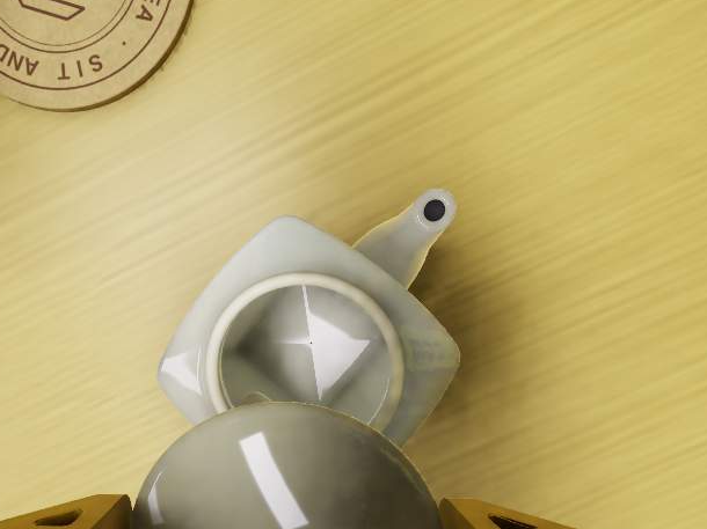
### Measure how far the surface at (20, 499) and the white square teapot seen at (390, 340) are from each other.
166 mm

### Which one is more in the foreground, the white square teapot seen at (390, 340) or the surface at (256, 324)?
the white square teapot seen at (390, 340)

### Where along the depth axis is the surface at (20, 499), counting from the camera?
181 mm

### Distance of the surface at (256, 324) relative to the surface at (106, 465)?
82 mm

